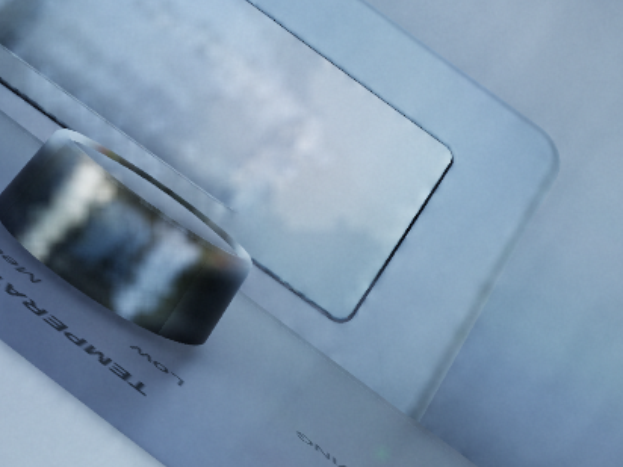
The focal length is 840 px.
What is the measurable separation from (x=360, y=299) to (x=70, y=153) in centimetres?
16.7

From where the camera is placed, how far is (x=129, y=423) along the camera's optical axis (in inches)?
4.48

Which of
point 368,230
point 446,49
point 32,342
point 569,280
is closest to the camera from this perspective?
point 32,342

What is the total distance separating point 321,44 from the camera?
341mm

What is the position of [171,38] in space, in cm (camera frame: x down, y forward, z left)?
(-7.5, 32.5, 5.4)

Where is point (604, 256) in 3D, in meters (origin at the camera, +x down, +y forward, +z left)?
(0.009, 0.345, -0.122)

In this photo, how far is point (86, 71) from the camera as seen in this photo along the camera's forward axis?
12.55 inches

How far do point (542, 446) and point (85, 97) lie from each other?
0.213 meters

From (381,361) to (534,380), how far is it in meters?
0.063

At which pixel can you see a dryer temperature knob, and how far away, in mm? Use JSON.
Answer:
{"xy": [92, 189], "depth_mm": 151}

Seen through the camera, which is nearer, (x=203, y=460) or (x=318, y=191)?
(x=203, y=460)

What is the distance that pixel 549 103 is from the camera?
14.46 inches

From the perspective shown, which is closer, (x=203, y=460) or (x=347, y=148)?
(x=203, y=460)

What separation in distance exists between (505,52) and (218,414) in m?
0.274

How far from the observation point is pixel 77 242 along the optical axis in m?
0.150

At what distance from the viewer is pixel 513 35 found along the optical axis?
1.234ft

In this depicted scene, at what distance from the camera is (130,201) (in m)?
0.151

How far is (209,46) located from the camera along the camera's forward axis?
32.7 centimetres
